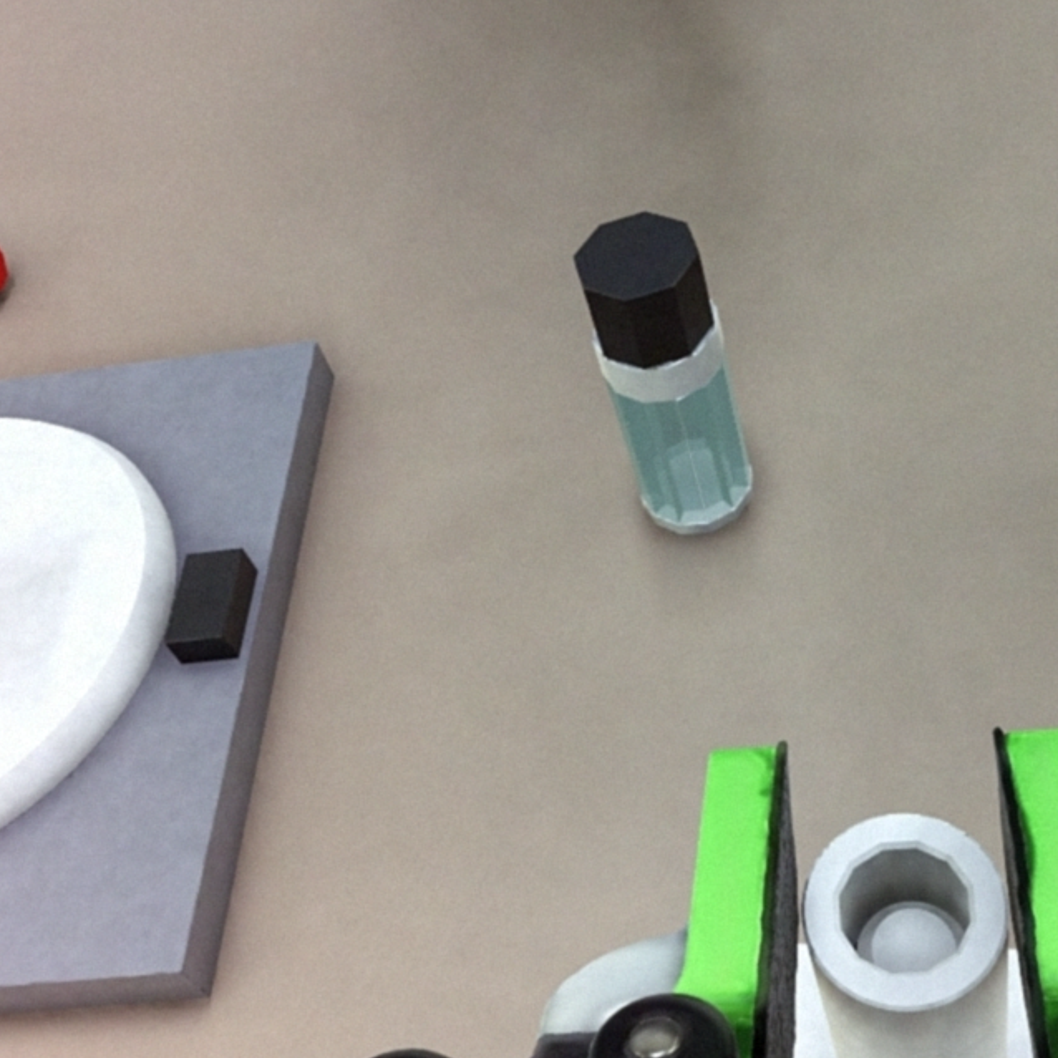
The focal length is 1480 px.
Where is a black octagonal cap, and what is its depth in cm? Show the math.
Location: (630, 277)
Edges: (624, 217), (668, 361)
Apparent size = √((668 − 624)² + (361 − 217)²) = 151 px
True size ≈ 3.1 cm
Depth = focal length × true size / apparent size = 1480 × 3.1 / 151 = 30.4 cm
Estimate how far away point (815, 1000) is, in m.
0.231
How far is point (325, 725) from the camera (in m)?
0.326
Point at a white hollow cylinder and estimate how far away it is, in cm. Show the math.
Location: (919, 1030)
Edges: (809, 953), (1007, 953)
Apparent size = 1007 − 809 = 198 px
True size ≈ 2.1 cm
Depth = focal length × true size / apparent size = 1480 × 2.1 / 198 = 15.7 cm
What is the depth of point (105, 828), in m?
0.301
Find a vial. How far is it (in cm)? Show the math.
Location: (664, 413)
Edges: (623, 437), (737, 409)
Apparent size = √((737 − 623)² + (437 − 409)²) = 117 px
True size ≈ 2.6 cm
Depth = focal length × true size / apparent size = 1480 × 2.6 / 117 = 32.9 cm
